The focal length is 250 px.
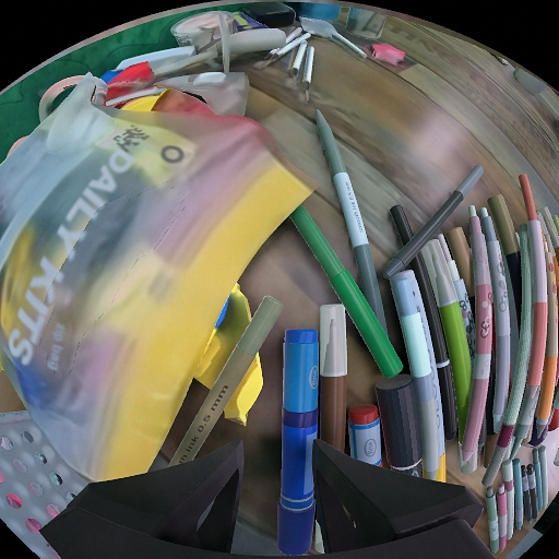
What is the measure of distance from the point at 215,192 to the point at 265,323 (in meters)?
0.06

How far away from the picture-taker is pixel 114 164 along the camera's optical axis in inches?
3.08

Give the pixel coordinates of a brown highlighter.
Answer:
(330, 380)

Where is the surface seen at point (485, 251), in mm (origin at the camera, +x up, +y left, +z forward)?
(16, -115, 108)

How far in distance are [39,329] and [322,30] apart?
31.3cm

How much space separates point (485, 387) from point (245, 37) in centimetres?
28.3

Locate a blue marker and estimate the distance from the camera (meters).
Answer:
[300,412], 0.099 meters

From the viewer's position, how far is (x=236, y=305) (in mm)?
110

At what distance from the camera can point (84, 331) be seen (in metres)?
0.08

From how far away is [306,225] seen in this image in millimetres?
117

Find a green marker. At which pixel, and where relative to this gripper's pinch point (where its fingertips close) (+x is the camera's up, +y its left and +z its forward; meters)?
(354,296), offset (0.067, -0.034, 0.015)

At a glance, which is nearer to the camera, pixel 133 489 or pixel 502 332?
pixel 133 489

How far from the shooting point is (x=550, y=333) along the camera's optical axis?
81 mm

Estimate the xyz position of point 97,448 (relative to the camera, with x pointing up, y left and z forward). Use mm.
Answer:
(-75, 81, 74)

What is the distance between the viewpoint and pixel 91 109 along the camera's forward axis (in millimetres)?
92

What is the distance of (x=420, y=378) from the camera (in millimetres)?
98

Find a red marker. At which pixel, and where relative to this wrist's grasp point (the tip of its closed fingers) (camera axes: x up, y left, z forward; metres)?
(359, 424), offset (0.008, -0.038, 0.007)

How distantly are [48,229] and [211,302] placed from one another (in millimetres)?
74

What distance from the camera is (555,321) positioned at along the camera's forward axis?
8.0 cm

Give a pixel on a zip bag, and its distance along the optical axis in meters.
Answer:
(96, 191), 0.072 meters

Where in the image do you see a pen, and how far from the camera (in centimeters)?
(323, 131), 13.4 centimeters

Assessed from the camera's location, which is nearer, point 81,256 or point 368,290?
point 81,256
